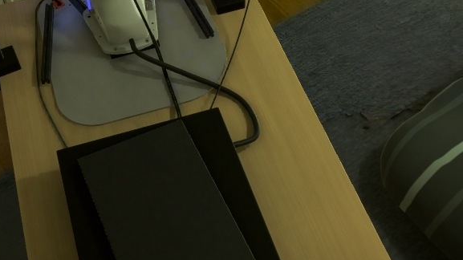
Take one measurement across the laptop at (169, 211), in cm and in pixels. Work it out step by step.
Real size ≈ 22.8 cm
Opposite edges: (106, 236), (219, 192)
Apparent size = √((219 − 106)² + (236 − 192)²) = 121 px
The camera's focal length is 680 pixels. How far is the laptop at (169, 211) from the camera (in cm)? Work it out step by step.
Depth = focal length × real size ÷ apparent size = 680 × 22.8 ÷ 121 = 128.1 cm
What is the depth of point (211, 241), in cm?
123.0
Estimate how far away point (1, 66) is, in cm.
163.3
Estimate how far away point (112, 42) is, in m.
1.64
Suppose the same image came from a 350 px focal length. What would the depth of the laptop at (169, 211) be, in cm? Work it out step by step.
Depth = focal length × real size ÷ apparent size = 350 × 22.8 ÷ 121 = 66.0 cm
